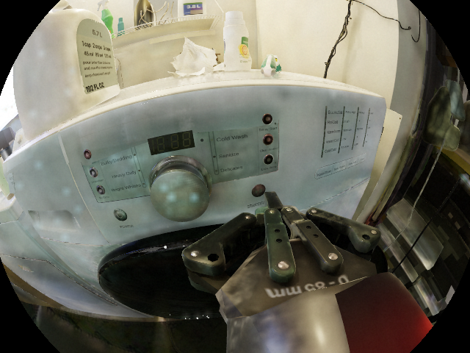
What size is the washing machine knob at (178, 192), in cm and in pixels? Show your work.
Physical size ≈ 5.2 cm
Edge pixels: (167, 165), (190, 221)
Size in the image = √((190 − 167)² + (221 − 165)²) = 61 px
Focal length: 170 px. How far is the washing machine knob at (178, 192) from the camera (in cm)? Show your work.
Distance from the camera = focal length × physical size ÷ size in the image = 170 × 5.2 ÷ 61 = 14.5 cm
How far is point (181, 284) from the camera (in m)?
0.203
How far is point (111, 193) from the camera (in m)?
0.142
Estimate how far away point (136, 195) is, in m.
0.149
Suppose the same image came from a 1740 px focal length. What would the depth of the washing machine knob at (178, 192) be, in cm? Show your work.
Distance from the camera = focal length × physical size ÷ size in the image = 1740 × 5.2 ÷ 61 = 148.3 cm
